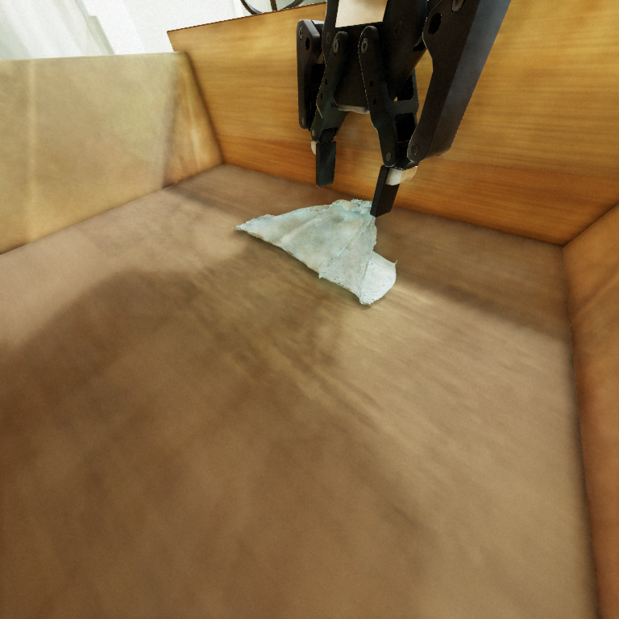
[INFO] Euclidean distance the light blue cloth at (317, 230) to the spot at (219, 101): 26.5 centimetres
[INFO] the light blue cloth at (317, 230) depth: 18.4 centimetres
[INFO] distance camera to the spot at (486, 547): 7.0 centimetres
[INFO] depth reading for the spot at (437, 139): 10.7 centimetres
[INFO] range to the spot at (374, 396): 10.2 centimetres
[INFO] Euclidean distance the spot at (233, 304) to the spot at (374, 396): 11.6 centimetres
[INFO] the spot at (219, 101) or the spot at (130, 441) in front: the spot at (130, 441)
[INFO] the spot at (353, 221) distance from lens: 18.5 centimetres
